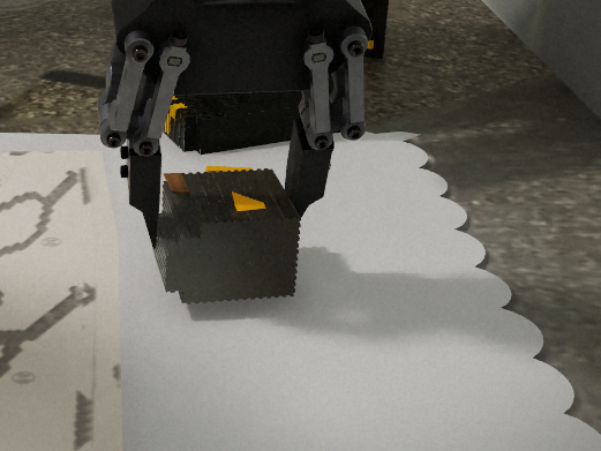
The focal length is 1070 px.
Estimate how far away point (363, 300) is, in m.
0.471
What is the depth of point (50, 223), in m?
0.516
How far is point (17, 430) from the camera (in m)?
0.383
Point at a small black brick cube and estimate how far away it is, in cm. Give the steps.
Position in the image: (212, 223)
Edges: (157, 235), (298, 235)
Span in the image = 298 − 157 = 141 px
Actual span ≈ 6.0 cm
Distance = focal length × actual span / span in the image = 1070 × 6.0 / 141 = 45.5 cm
